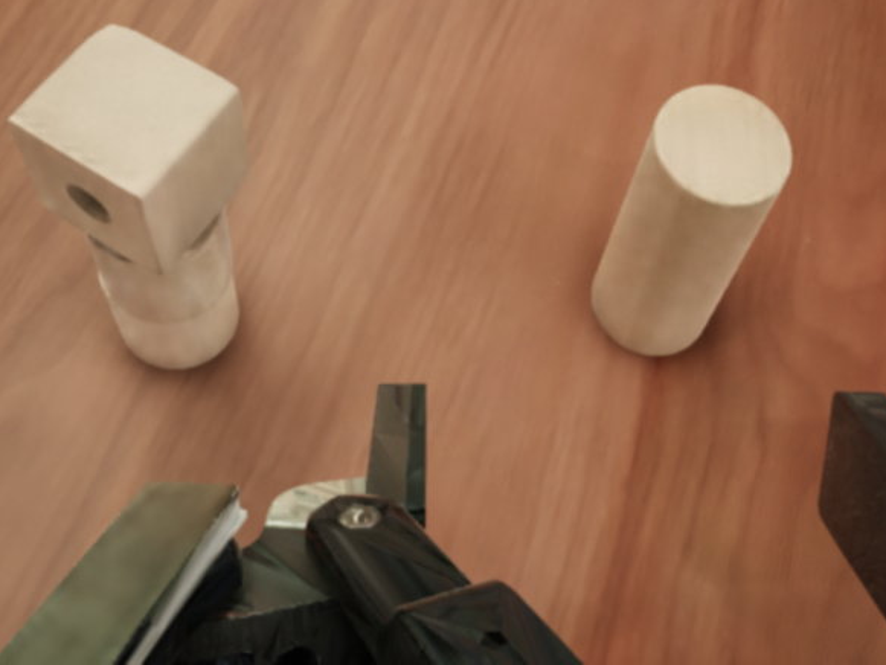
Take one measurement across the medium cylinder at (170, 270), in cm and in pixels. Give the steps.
Physical span ≈ 2.7 cm
Opposite edges: (103, 283), (231, 259)
Span in the image = √((231 − 103)² + (283 − 259)²) = 130 px
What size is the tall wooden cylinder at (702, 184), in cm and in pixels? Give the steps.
Physical span ≈ 7.1 cm
Opposite edges: (623, 345), (748, 94)
Span in the image = √((748 − 623)² + (345 − 94)²) = 280 px
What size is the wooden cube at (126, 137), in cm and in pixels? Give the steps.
Physical span ≈ 4.1 cm
Opposite edges: (44, 82), (226, 204)
Span in the image = √((226 − 44)² + (204 − 82)²) = 219 px
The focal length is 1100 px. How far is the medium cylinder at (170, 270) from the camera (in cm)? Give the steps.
Distance from the camera = focal length × physical span ÷ span in the image = 1100 × 2.7 ÷ 130 = 22.8 cm
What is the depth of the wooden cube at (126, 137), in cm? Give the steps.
Distance from the camera = focal length × physical span ÷ span in the image = 1100 × 4.1 ÷ 219 = 20.6 cm
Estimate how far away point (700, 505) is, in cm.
26.8
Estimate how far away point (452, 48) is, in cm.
31.9
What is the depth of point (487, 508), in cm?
26.2
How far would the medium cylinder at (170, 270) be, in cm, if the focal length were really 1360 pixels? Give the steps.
Distance from the camera = focal length × physical span ÷ span in the image = 1360 × 2.7 ÷ 130 = 28.2 cm
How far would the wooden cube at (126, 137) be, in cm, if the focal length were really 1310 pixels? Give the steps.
Distance from the camera = focal length × physical span ÷ span in the image = 1310 × 4.1 ÷ 219 = 24.5 cm
